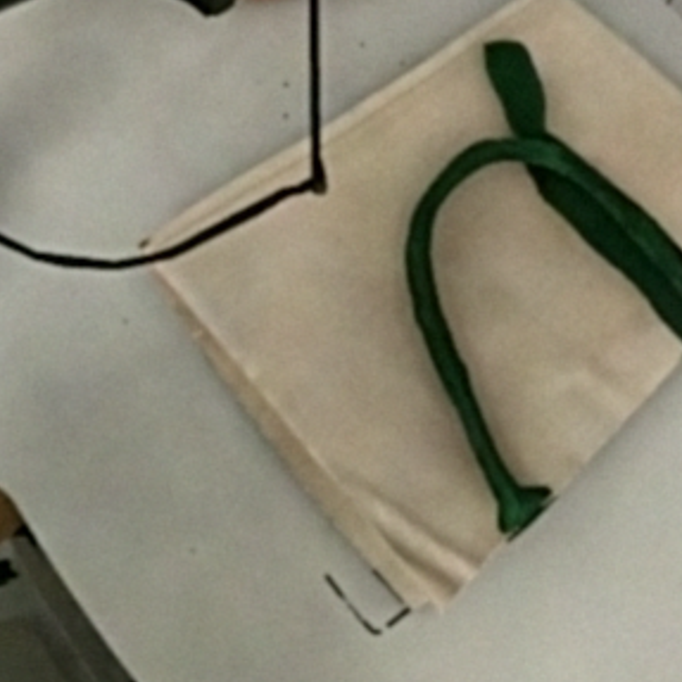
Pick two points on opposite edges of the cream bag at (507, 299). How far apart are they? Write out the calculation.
True span ≈ 24.0 cm
Endpoints: (343, 114), (620, 426)
Span in the image = √((620 - 343)² + (426 - 114)²) = 417 px
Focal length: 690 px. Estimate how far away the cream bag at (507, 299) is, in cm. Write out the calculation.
Distance = focal length × true span / span in the image = 690 × 24.0 / 417 = 39.7 cm
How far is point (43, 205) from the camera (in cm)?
40.7
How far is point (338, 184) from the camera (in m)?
0.393
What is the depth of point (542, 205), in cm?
39.8
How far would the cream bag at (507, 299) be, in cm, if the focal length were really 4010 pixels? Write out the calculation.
Distance = focal length × true span / span in the image = 4010 × 24.0 / 417 = 230.8 cm
